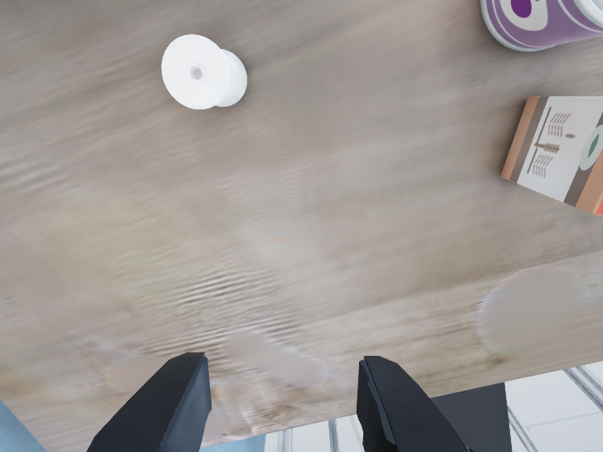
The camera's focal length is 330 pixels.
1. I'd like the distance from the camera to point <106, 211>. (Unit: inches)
Its depth is about 8.5 in.
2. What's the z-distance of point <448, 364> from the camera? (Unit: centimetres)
Depth: 26.3 cm.
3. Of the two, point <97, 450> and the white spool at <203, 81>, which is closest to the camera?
Point <97, 450> is closest.
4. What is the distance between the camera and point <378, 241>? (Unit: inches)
8.8 in, roughly.
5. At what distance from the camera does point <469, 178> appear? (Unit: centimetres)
I'd estimate 20.7 cm.
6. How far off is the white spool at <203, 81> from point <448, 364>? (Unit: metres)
~0.267 m
